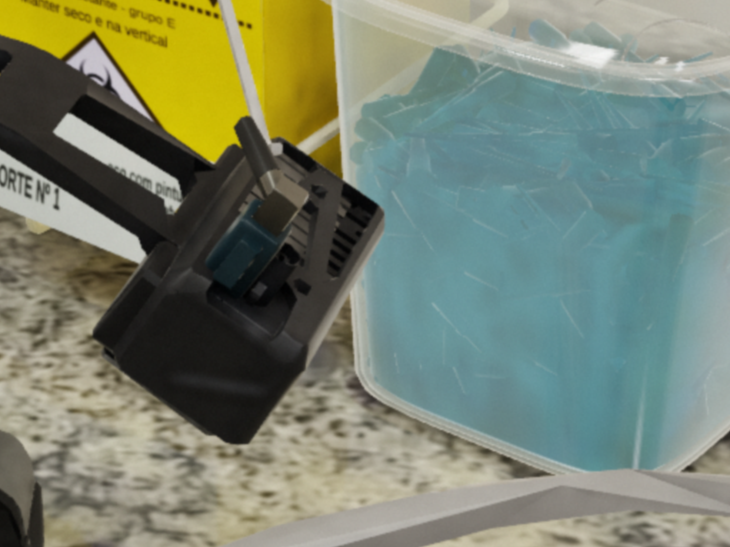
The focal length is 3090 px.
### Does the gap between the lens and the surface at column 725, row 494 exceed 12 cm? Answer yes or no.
Yes.

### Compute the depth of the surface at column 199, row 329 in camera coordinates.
Approx. 60.5 cm.

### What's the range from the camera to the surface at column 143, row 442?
Approx. 85.6 cm.

